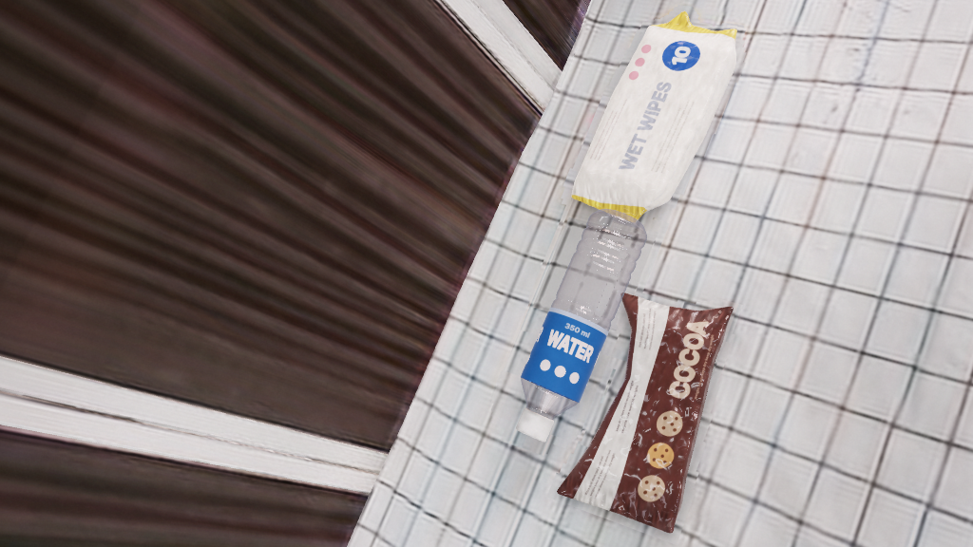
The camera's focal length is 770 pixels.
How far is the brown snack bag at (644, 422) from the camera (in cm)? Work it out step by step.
True size ≈ 19.2 cm
Opposite edges: (614, 512), (683, 308)
Size in pixels = √((683 - 614)² + (512 - 308)²) = 215 px
Distance = focal length × true size / size in pixels = 770 × 19.2 / 215 = 68.8 cm
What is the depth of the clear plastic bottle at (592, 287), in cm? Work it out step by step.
True size ≈ 20.2 cm
Opposite edges: (539, 413), (625, 213)
Size in pixels = √((625 - 539)² + (413 - 213)²) = 218 px
Distance = focal length × true size / size in pixels = 770 × 20.2 / 218 = 71.3 cm
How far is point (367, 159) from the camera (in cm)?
77.8
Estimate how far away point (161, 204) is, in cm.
62.0
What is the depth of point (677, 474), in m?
0.642
